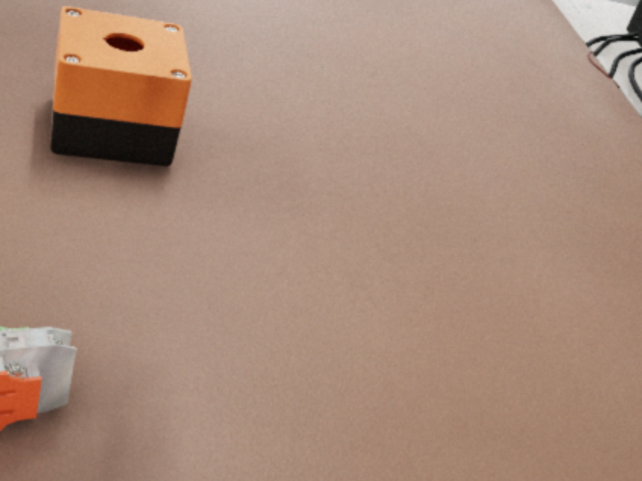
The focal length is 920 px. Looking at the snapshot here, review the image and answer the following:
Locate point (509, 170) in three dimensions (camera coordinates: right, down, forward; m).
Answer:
(0.138, -0.052, 0.672)

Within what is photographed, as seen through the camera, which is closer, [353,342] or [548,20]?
[353,342]

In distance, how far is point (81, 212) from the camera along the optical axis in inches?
19.62

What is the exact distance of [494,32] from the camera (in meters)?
0.896

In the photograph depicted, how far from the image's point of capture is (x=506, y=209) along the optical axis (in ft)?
2.049

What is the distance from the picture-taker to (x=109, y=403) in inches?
15.70

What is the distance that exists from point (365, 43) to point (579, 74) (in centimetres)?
21.9

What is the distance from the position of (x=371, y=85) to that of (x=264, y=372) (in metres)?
0.348

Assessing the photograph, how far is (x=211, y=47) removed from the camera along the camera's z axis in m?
0.702

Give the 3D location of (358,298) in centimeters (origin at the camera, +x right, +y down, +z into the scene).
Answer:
(2.0, 3.2, 50.3)

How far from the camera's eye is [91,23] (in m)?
0.542

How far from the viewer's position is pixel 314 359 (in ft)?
1.493

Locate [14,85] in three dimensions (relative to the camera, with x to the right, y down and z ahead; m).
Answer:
(-0.195, -0.099, 0.583)

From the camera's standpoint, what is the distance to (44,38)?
2.110ft

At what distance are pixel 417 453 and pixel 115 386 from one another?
140 millimetres

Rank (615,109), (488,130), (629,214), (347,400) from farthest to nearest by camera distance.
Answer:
(615,109)
(488,130)
(629,214)
(347,400)

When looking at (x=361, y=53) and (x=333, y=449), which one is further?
(x=361, y=53)

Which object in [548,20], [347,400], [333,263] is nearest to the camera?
[347,400]

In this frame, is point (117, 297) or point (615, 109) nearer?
point (117, 297)

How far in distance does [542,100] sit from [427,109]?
133 millimetres

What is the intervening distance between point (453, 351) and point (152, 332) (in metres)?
0.159

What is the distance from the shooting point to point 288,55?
0.728 m

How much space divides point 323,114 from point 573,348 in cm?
25.3
